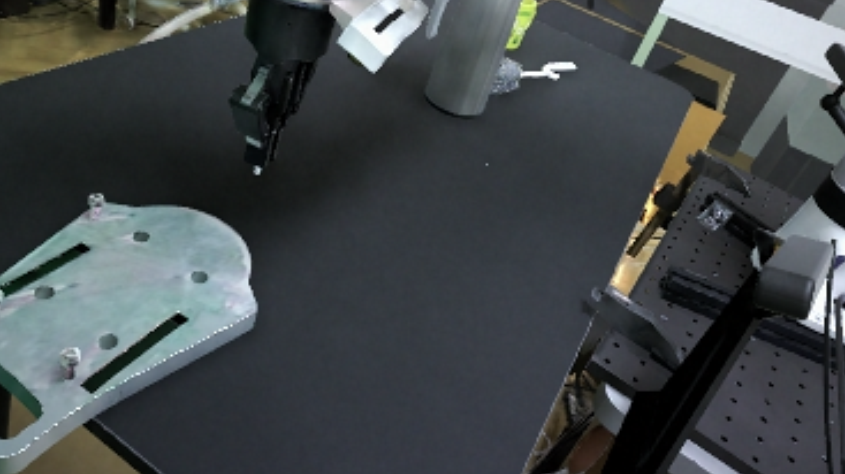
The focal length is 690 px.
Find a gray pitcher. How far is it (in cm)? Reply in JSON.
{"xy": [466, 72], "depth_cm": 99.3}
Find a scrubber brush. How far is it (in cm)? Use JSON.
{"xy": [505, 70], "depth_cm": 111.9}
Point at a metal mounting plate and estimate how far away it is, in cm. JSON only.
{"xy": [67, 288], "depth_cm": 55.1}
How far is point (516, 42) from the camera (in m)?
1.336
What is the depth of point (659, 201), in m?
1.154
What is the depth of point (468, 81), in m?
1.000
